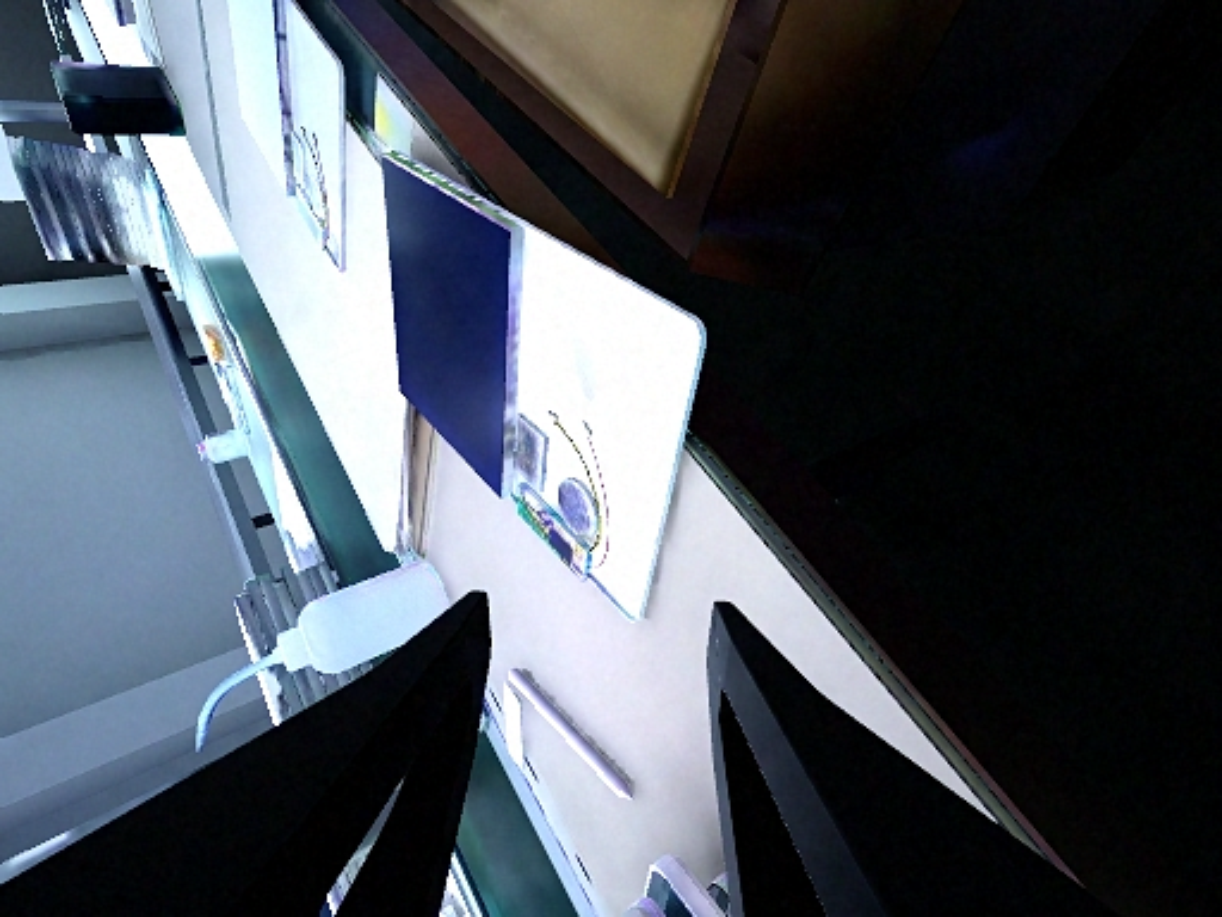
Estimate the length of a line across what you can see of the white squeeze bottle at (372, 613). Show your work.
True size ≈ 5.8 cm
Opposite edges: (360, 582), (387, 651)
Size in pixels = √((387 - 360)² + (651 - 582)²) = 74 px
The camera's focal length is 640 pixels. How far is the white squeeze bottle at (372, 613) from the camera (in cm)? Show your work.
Depth = focal length × true size / size in pixels = 640 × 5.8 / 74 = 50.2 cm
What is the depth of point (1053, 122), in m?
0.46
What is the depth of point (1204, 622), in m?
0.74
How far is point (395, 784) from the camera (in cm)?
7.1
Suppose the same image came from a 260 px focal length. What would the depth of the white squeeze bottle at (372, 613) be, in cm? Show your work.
Depth = focal length × true size / size in pixels = 260 × 5.8 / 74 = 20.4 cm
